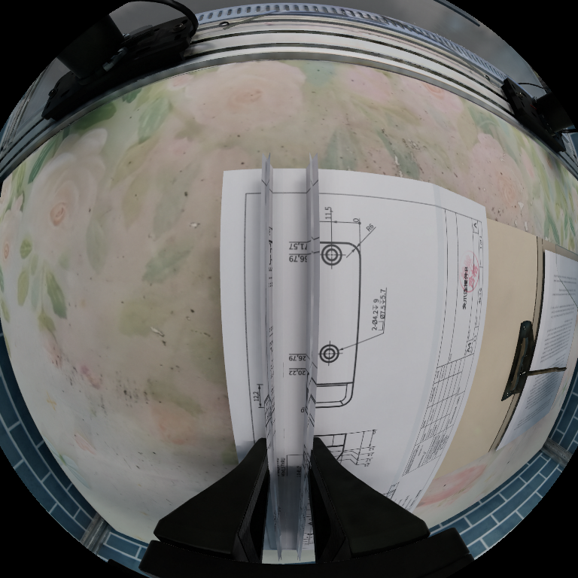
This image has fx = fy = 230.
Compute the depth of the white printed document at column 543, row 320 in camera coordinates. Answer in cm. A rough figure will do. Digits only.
15
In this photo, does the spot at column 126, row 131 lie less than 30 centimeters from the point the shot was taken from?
Yep
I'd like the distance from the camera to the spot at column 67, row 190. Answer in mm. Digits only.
123
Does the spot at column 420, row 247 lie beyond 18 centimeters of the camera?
Nope
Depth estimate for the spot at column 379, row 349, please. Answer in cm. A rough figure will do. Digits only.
9
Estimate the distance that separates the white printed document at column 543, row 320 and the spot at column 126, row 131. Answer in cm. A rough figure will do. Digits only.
49
